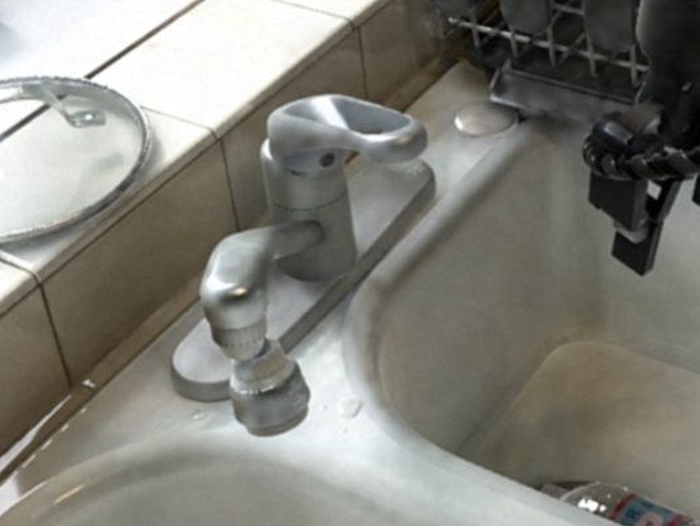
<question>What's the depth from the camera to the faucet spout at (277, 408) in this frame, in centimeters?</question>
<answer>Approximately 62.6 centimeters</answer>
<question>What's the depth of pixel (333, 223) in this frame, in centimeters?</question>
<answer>Approximately 85.6 centimeters</answer>
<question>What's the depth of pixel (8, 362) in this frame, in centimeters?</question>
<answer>Approximately 79.0 centimeters</answer>
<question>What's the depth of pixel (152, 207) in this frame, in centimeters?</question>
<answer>Approximately 85.3 centimeters</answer>
